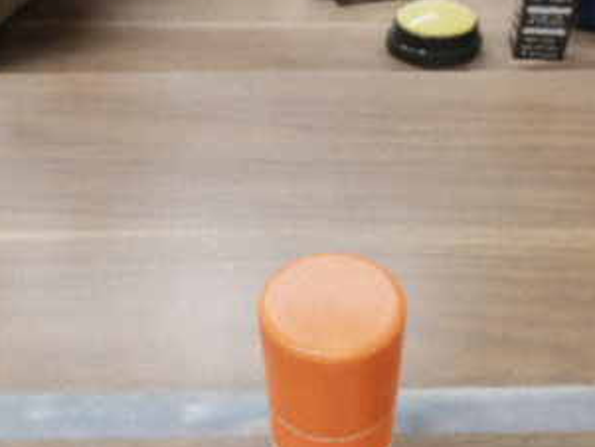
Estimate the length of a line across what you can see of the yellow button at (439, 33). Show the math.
True size ≈ 8.2 cm
Edge pixels: (387, 33), (480, 33)
Size in the image = 480 - 387 = 93 px
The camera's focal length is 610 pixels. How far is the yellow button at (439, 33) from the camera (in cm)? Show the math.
Depth = focal length · true size / size in the image = 610 · 8.2 / 93 = 53.8 cm
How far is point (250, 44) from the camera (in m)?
0.571
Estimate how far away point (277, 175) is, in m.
0.321
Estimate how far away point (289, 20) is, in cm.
61.4
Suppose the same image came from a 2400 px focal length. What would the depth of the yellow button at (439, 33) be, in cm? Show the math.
Depth = focal length · true size / size in the image = 2400 · 8.2 / 93 = 211.6 cm
